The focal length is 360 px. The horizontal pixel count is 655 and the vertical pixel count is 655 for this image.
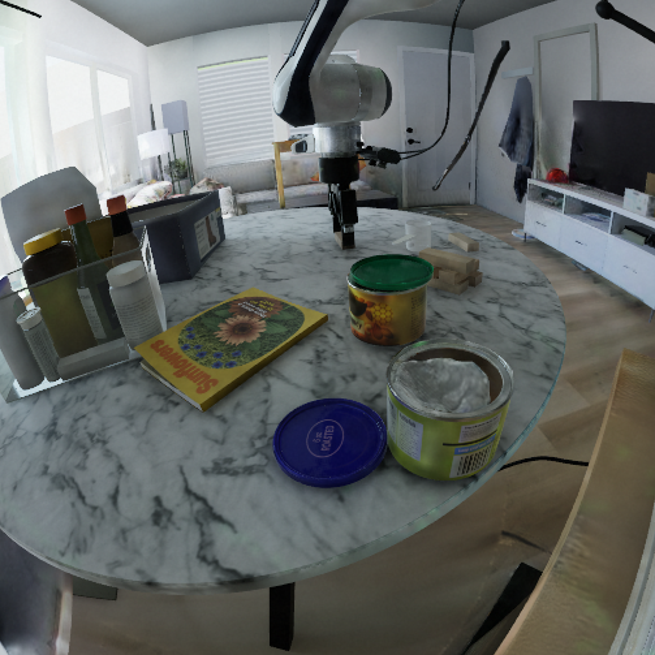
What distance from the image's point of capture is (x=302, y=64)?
377 mm

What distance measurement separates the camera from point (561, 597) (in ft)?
0.488

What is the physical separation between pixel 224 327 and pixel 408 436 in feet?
0.864

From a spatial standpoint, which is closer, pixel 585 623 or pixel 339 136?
pixel 585 623

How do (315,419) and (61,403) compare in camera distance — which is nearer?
(315,419)

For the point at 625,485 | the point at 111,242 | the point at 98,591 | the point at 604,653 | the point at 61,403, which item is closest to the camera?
the point at 604,653

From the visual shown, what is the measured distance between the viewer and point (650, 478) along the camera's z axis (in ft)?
0.651

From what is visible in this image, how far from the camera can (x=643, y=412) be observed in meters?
0.260

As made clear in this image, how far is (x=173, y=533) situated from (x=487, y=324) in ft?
1.210

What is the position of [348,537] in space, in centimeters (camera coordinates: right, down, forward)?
(1.1, 12.7, 19.4)

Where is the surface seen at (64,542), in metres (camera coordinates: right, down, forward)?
(-0.196, 0.154, 0.185)

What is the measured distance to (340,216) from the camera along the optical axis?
614mm

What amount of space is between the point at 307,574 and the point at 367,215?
0.841 m

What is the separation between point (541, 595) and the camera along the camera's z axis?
0.155m

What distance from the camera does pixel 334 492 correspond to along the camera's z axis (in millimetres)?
225

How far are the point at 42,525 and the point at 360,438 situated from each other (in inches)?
10.58

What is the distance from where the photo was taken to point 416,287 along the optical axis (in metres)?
0.339
